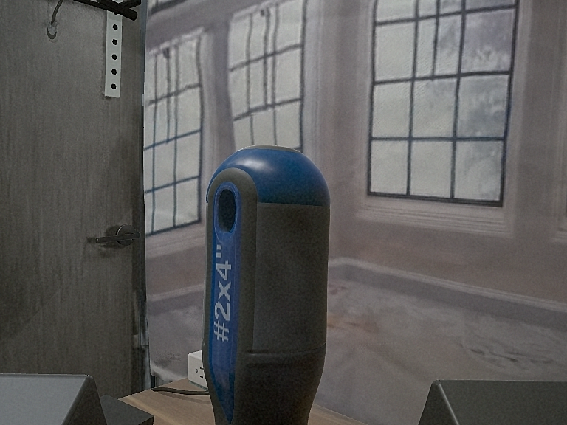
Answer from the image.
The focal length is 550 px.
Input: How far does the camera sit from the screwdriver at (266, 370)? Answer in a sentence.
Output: The screwdriver at (266, 370) is at a depth of 0.132 m.
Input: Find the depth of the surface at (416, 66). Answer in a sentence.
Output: Looking through the camera, the surface at (416, 66) is about 0.641 m away.
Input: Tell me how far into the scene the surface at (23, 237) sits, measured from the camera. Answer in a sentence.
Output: The distance between the lens and the surface at (23, 237) is 1.883 m.
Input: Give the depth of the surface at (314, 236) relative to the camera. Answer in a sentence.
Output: The range from the camera to the surface at (314, 236) is 0.138 m.
